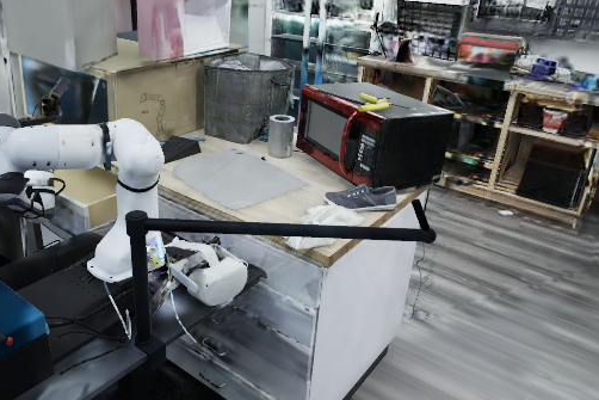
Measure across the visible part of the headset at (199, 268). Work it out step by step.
Actual size: about 23.7 cm
Edges: (165, 255), (243, 287)
Size in the image = sqrt((243 - 165)^2 + (287 - 255)^2) = 84 px
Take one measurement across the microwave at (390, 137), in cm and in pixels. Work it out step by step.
Actual size: about 57.0 cm
Edges: (298, 125), (447, 146)
Size in the image = sqrt((447 - 298)^2 + (146 - 125)^2) = 150 px
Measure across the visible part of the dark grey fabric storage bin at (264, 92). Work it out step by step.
Actual size: about 39.4 cm
Edges: (204, 98), (293, 98)
Size in the image = 293 - 204 = 89 px
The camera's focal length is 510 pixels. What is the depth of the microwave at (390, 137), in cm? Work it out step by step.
Depth = focal length * actual size / size in the image = 510 * 57.0 / 150 = 193.8 cm
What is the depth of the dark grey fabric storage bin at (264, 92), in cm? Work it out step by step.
Depth = focal length * actual size / size in the image = 510 * 39.4 / 89 = 225.8 cm
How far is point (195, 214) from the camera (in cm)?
168.5
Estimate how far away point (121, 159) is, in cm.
126.7
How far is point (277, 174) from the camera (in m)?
1.877
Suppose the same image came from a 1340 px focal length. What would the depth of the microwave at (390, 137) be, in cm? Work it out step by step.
Depth = focal length * actual size / size in the image = 1340 * 57.0 / 150 = 509.2 cm
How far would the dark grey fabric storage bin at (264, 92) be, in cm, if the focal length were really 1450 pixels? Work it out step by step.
Depth = focal length * actual size / size in the image = 1450 * 39.4 / 89 = 641.9 cm
